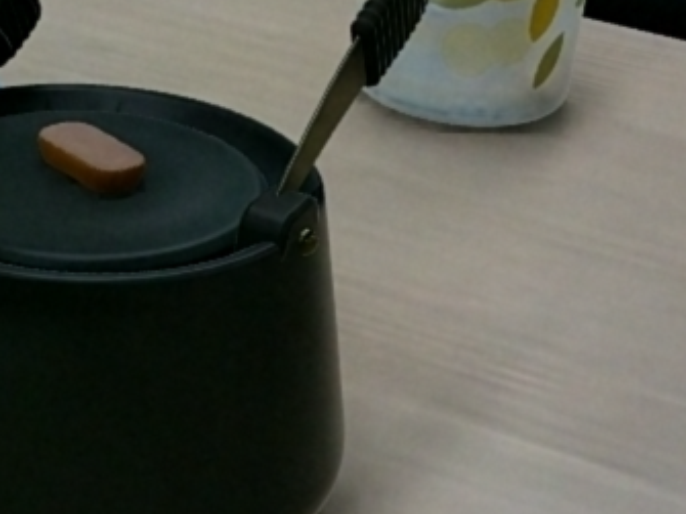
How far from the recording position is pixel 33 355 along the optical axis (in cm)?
24.7

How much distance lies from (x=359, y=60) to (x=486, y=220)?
0.492 ft

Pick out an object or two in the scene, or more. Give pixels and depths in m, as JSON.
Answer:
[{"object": "black kettle", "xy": [13, 367], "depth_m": 0.248}]

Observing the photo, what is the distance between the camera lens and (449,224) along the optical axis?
1.384 feet

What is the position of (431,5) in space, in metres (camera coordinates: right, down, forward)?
(0.024, -0.069, 0.462)

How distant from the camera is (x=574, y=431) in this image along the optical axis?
341 millimetres

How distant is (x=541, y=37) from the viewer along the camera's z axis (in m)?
0.469

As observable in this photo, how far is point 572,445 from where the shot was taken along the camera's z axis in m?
0.336

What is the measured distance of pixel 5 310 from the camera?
24.5 cm

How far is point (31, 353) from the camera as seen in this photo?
0.247m

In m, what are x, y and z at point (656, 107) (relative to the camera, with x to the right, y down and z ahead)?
(0.094, -0.045, 0.508)

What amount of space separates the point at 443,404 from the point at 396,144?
135mm

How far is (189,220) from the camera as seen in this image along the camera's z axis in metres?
0.268
